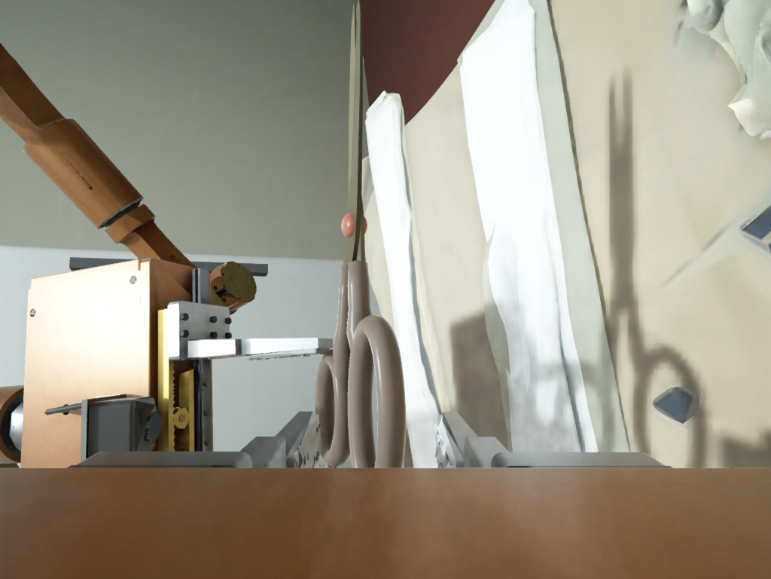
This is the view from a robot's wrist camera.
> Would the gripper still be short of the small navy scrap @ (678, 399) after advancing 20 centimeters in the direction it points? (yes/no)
No
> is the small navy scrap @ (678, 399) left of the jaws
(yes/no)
No
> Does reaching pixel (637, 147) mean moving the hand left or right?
right
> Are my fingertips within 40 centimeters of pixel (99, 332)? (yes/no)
Yes
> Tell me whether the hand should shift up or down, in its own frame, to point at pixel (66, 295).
up
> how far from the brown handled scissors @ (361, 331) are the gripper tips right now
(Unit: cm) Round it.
4
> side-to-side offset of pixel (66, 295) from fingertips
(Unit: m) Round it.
0.16 left
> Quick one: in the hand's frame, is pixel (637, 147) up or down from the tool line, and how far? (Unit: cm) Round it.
12 up
